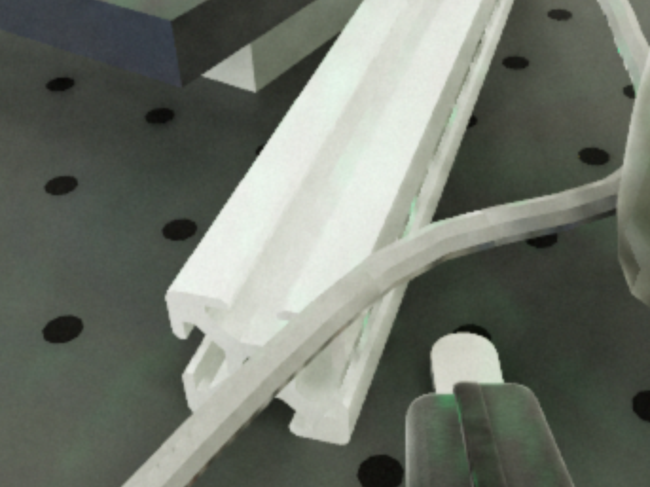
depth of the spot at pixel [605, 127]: 6 inches
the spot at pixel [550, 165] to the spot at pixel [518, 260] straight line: 1 inch
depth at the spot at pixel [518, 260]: 5 inches
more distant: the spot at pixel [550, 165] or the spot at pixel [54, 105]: The spot at pixel [54, 105]
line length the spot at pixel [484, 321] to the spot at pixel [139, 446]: 2 inches
